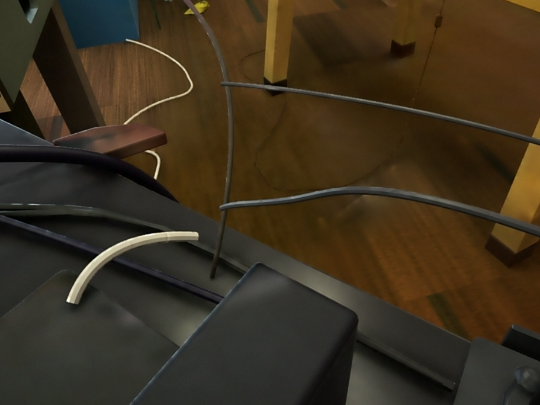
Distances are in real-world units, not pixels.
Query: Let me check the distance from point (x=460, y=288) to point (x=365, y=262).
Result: About 25 centimeters
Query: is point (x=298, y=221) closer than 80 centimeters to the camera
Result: No
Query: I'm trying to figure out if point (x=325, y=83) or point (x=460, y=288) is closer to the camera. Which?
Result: Point (x=460, y=288)
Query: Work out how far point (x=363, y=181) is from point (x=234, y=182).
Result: About 43 centimeters
